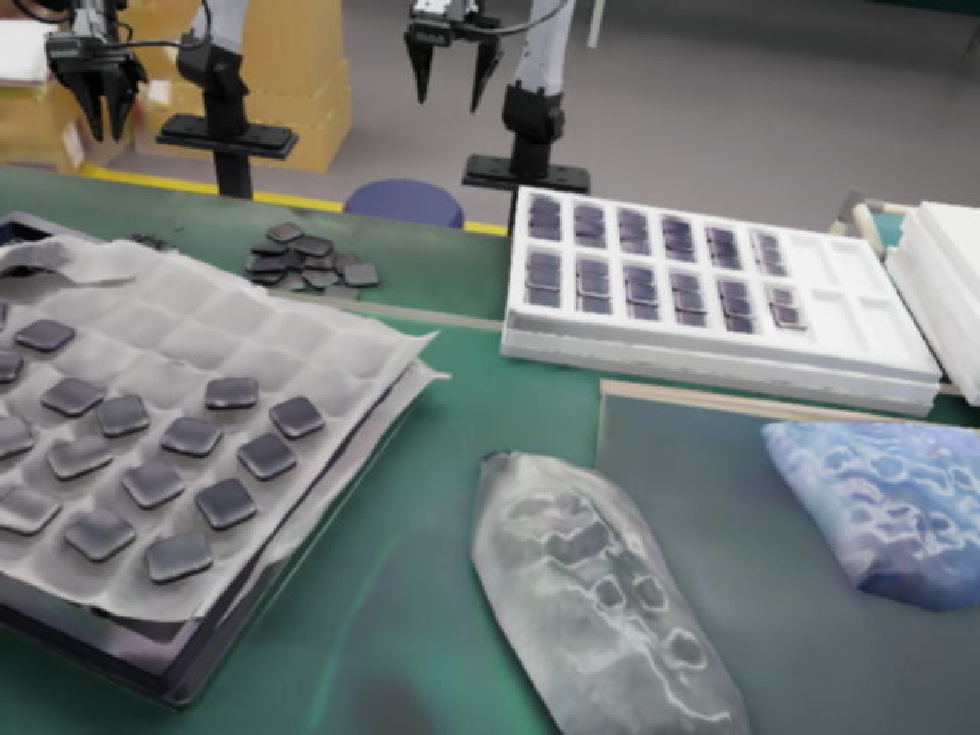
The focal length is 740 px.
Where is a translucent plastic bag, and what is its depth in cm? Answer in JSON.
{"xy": [567, 605], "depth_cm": 58.0}
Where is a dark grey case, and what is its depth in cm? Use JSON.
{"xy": [166, 484], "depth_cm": 61.1}
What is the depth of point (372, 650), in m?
0.594
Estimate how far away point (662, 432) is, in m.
0.803
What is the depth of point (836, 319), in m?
0.950
